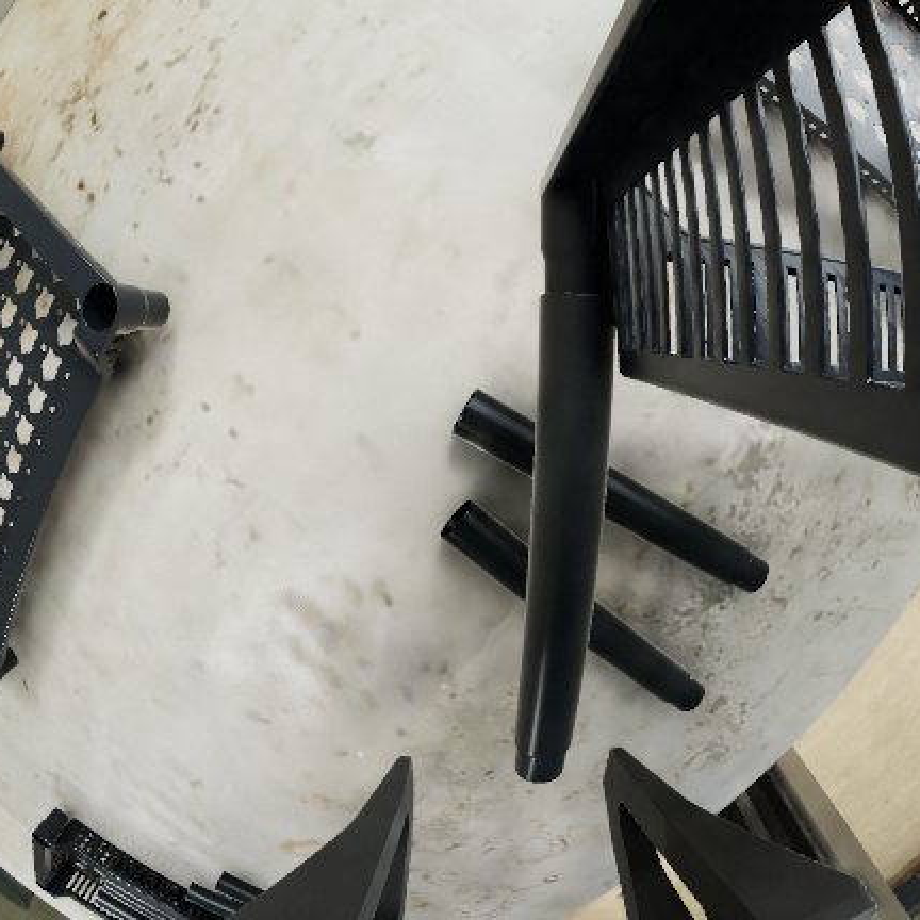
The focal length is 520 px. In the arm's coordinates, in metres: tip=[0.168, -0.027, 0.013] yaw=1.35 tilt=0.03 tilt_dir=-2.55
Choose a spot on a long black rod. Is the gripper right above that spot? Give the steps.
Long black rod: pixel (695, 535)
Going straight down, the gripper lands at: (497, 607)
Error right in the image ≈ 0.070 m
Error up in the image ≈ 0.035 m
Image right, in the arm's axes = (cos(yaw), sin(yaw)) = (cos(1.35), sin(1.35)) = (0.219, 0.976)
Image up, in the arm's axes = (-sin(yaw), cos(yaw)) = (-0.976, 0.219)
Move = error right * image right + error up * image up = 0.070 * (0.219, 0.976) + 0.035 * (-0.976, 0.219) = (-0.019, 0.076) m
New position = tip + move = (0.168, -0.027) + (-0.019, 0.076) = (0.149, 0.049) m
Distance to move = sqrt((-0.019)^2 + 0.076^2) = 0.078 m
Lined up (within 0.02 m)? 0.078 >= 0.02, so no
